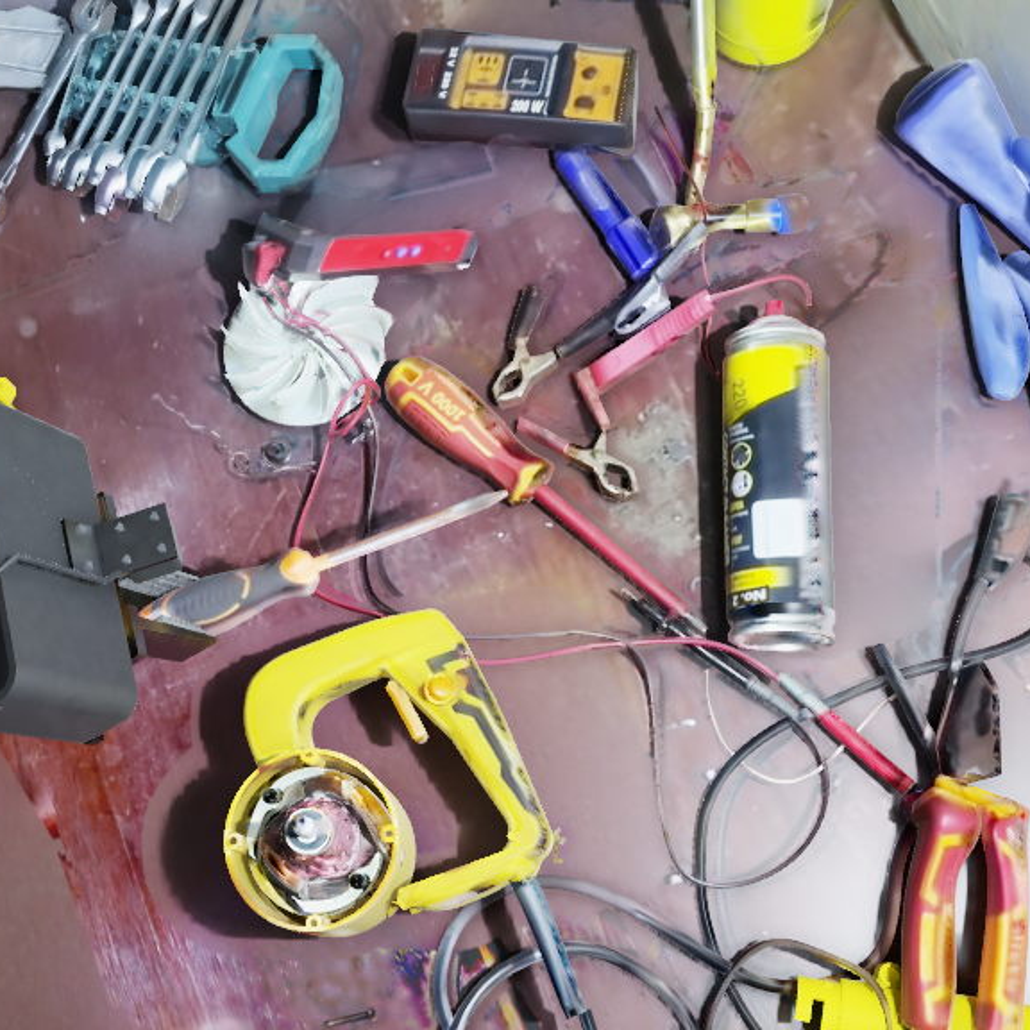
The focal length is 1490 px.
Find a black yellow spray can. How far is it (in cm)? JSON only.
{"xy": [771, 558], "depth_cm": 72.7}
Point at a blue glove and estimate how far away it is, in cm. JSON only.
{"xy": [1005, 167], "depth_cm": 78.5}
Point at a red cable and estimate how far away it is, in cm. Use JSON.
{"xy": [371, 383], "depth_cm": 81.9}
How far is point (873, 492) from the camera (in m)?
0.782
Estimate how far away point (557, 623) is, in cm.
79.2
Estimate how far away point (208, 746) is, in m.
0.806
